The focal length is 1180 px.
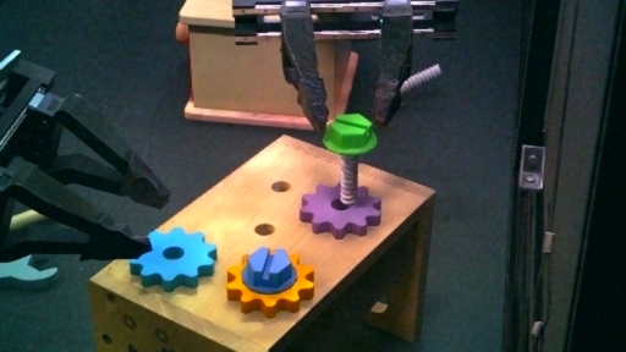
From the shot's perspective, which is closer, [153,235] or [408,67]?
[153,235]

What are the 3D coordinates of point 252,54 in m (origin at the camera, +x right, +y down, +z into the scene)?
(-0.055, -0.111, 1.074)

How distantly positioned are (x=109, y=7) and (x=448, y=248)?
0.555 m

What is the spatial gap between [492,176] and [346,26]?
0.987ft

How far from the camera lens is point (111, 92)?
115.9cm

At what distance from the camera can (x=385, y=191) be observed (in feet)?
2.607

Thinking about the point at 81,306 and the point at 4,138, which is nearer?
the point at 4,138

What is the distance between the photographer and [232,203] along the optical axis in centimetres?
78.0

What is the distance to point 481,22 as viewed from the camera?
51.12 inches

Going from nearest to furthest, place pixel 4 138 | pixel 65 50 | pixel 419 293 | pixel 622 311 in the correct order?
pixel 622 311
pixel 4 138
pixel 419 293
pixel 65 50

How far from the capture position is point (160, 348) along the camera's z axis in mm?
701

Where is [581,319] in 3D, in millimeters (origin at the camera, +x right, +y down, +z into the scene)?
(77, 41, 336)

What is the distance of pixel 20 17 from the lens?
1294 millimetres

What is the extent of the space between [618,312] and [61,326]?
59.9cm

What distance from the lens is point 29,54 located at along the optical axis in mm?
1223

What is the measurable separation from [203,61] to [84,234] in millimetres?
476

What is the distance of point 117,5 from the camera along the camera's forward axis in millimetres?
1323
